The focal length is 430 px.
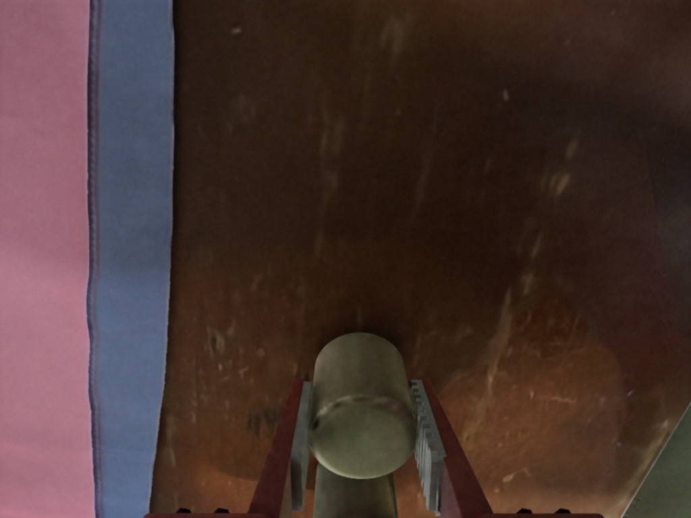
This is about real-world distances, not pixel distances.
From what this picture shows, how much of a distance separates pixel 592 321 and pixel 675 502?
167.5 cm

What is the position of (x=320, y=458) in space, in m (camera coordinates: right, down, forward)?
(-0.008, 0.067, 0.145)

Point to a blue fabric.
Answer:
(135,29)

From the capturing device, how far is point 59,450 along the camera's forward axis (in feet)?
0.684

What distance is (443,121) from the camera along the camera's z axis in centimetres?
15.3

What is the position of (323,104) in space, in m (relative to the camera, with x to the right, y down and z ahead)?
(-0.008, -0.054, 0.151)

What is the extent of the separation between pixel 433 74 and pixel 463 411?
0.486ft

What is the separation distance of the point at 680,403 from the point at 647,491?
153.3cm

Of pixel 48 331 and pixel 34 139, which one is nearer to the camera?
pixel 34 139

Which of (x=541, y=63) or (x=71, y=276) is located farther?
(x=71, y=276)

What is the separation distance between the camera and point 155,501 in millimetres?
227

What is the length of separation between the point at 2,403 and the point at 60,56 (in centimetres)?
15.8

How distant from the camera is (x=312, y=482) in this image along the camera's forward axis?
8.72 inches

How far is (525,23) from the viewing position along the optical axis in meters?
0.141

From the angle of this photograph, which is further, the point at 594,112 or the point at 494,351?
the point at 494,351

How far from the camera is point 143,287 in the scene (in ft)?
0.580

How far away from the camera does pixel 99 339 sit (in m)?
0.187

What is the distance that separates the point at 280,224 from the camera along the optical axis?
168 mm
